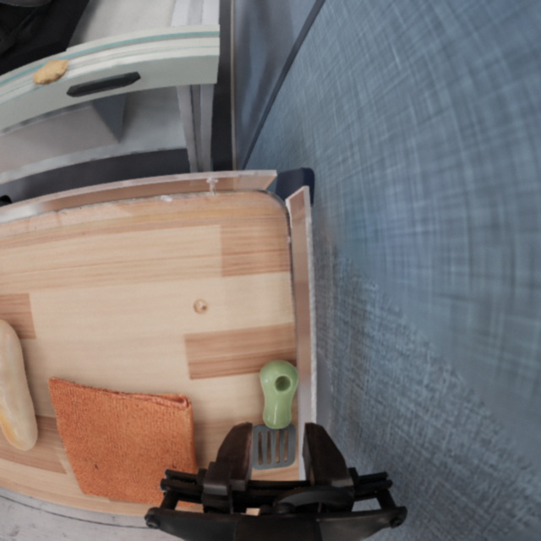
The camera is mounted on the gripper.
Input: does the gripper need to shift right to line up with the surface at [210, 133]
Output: nope
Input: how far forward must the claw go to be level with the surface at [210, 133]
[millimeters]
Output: Roughly 224 mm ahead of the tips.
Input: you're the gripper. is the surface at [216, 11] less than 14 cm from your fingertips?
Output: nope
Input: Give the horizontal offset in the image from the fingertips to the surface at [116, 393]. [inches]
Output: Looks like 3.9 in left.
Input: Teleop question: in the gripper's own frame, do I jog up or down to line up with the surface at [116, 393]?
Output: Move up.
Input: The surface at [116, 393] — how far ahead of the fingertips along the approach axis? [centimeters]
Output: 0.8 cm.
